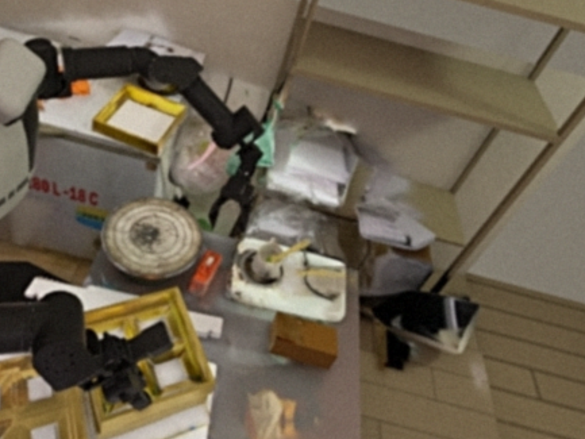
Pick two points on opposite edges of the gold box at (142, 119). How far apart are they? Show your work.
Actual size: about 27.5 cm
Edge pixels: (105, 104), (174, 132)
Apparent size = sqrt((174 - 105)^2 + (132 - 104)^2) = 74 px
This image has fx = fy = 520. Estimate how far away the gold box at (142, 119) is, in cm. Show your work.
Distance = focal length * actual size / apparent size = 520 * 27.5 / 74 = 193.2 cm
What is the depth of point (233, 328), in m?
1.438
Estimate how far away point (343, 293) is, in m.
1.563
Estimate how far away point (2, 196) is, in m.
1.196
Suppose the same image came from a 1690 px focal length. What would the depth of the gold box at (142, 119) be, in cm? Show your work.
Distance = focal length * actual size / apparent size = 1690 * 27.5 / 74 = 628.0 cm
